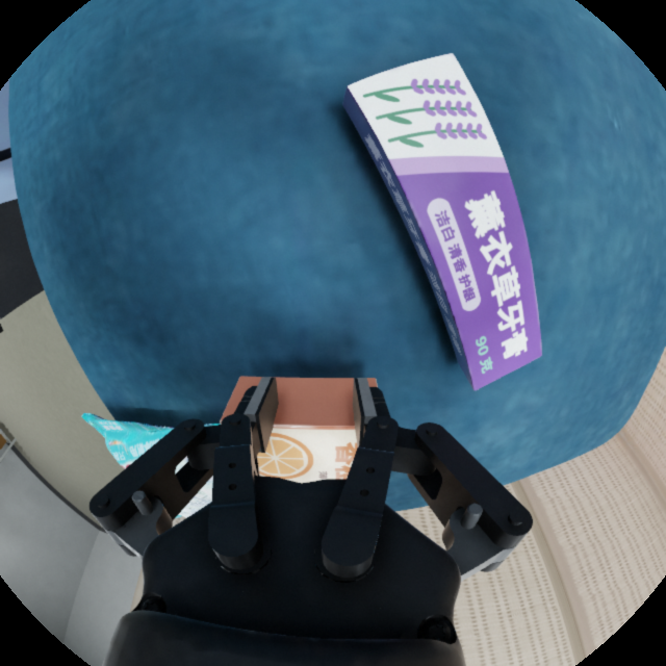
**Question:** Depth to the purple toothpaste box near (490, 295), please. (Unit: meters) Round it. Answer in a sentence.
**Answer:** The camera is separated from the purple toothpaste box near (490, 295) by 0.13 m.

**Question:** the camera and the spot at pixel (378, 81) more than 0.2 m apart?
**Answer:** No.

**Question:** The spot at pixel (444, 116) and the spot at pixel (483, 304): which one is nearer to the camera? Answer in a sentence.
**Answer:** From the camera's viewpoint, the closer of the spot at pixel (444, 116) and the spot at pixel (483, 304) is the spot at pixel (444, 116).

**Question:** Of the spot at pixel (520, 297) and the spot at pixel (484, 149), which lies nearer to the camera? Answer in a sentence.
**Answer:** Comparing how far the spot at pixel (520, 297) and the spot at pixel (484, 149) are from the camera, the nearer is the spot at pixel (484, 149).

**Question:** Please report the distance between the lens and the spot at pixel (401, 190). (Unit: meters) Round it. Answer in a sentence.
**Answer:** Measured from the camera, the spot at pixel (401, 190) is 0.11 m away.

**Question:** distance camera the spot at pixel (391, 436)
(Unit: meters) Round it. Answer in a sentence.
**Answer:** The camera sees the spot at pixel (391, 436) at a depth of 0.10 m.

